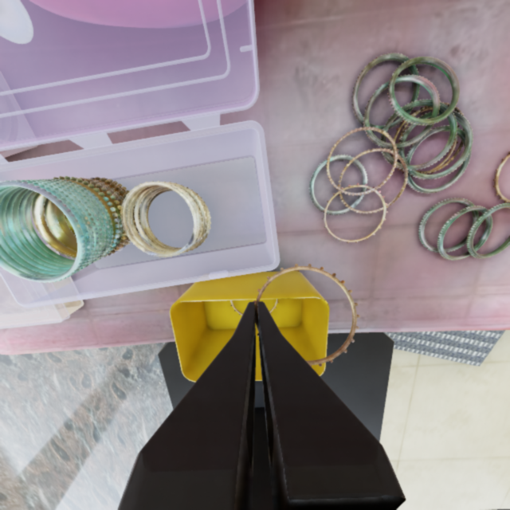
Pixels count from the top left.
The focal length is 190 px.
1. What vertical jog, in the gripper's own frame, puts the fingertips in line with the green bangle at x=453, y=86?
Up by 12.1 cm
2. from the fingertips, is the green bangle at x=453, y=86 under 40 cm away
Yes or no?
Yes
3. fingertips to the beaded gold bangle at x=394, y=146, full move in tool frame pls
Right by 11.7 cm / up by 8.0 cm / forward by 10.3 cm
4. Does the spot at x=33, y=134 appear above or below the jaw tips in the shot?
Above
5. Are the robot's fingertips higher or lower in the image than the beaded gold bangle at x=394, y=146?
Lower
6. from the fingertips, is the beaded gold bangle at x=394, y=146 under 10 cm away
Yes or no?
No
